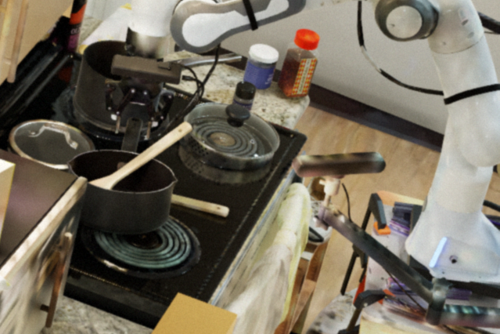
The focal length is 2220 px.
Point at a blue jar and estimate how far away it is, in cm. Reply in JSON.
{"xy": [263, 75], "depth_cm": 496.2}
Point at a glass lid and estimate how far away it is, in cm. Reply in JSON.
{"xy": [235, 136], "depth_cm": 458.1}
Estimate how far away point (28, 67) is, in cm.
465.8
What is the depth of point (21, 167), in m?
3.975
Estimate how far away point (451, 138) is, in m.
4.512
